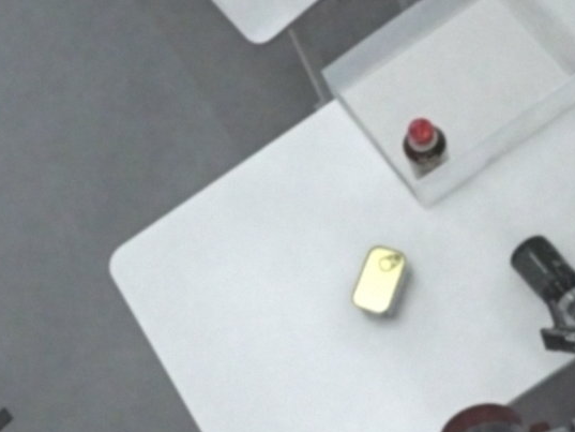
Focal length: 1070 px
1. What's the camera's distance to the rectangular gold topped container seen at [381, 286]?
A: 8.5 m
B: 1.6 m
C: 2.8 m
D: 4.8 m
B
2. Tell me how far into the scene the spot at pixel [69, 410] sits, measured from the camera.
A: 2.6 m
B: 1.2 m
A
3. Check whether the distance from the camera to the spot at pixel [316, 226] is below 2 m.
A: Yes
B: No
A
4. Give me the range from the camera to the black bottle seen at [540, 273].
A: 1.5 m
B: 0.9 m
A
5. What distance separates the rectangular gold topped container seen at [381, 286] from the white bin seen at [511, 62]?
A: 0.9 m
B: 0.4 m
B
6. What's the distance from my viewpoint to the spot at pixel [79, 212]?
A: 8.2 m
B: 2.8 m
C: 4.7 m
B
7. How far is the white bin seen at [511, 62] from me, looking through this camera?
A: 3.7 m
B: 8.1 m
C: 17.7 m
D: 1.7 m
D
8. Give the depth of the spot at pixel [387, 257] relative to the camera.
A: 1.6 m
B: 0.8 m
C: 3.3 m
A
